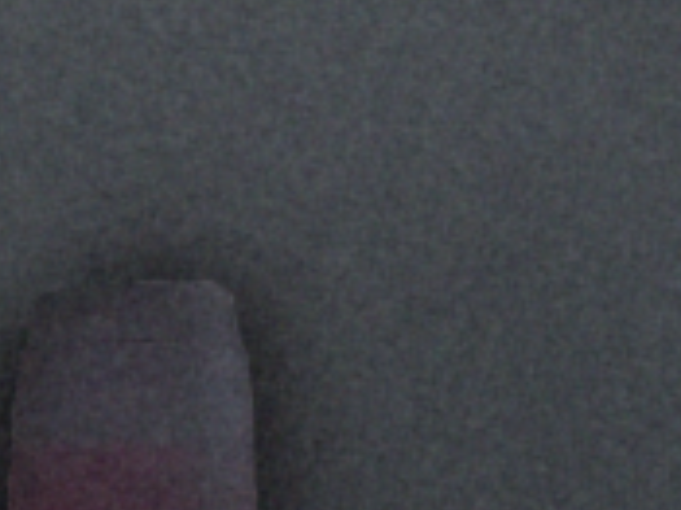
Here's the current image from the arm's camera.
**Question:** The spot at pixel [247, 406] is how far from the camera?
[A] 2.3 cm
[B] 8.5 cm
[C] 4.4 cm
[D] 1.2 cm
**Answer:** B

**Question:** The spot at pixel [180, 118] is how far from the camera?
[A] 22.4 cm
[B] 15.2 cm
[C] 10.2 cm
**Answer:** C

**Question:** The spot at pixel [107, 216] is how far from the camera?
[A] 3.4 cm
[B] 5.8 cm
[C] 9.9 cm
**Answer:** C

